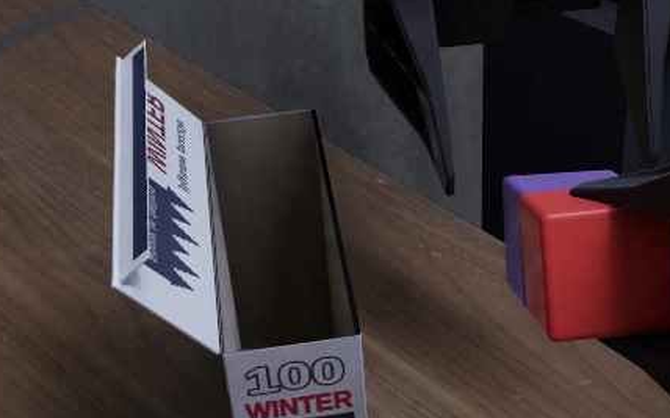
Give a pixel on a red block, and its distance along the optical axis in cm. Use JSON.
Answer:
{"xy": [590, 262], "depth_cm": 38.4}

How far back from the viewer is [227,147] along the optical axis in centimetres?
59.8

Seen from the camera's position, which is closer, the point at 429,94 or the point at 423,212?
the point at 429,94

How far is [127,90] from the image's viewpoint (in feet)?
1.757

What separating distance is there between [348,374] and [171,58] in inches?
18.87

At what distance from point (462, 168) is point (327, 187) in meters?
1.300

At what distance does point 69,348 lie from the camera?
69.2cm

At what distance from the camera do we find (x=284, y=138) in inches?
23.56

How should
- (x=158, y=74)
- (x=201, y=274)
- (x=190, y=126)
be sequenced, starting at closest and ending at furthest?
(x=201, y=274)
(x=190, y=126)
(x=158, y=74)

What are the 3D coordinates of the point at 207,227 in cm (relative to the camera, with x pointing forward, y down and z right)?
(52.5, 0.8, -5.3)

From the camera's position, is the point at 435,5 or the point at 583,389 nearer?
the point at 435,5

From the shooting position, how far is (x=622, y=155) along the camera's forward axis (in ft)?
3.141

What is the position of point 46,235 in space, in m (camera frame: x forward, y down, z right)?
(0.768, 0.016, -0.175)

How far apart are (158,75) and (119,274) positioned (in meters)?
0.468

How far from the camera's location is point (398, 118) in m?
1.675

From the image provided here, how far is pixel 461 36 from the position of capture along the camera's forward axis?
0.520 m

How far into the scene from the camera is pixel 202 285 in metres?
0.491

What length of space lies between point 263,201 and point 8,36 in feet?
1.359
